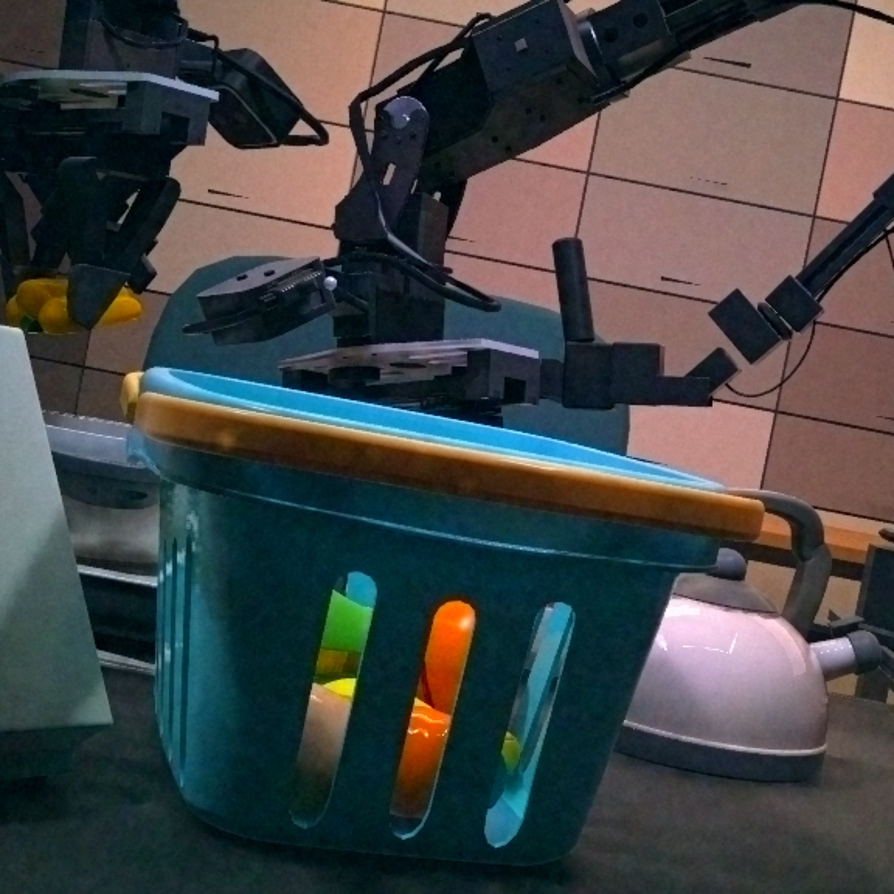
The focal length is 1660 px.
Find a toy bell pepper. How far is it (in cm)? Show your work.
Location: (51, 315)
Edge pixels: (42, 279), (47, 333)
Apparent size = √((47 - 42)² + (333 - 279)²) = 54 px
Actual size ≈ 2.7 cm
Distance from the camera = focal length × actual size / apparent size = 1660 × 2.7 / 54 = 83.0 cm
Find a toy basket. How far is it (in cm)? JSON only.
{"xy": [488, 528], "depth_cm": 47.1}
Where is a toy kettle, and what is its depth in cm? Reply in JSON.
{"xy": [702, 691], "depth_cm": 71.5}
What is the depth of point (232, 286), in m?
0.754
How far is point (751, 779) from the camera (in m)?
0.717
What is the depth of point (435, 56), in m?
0.802
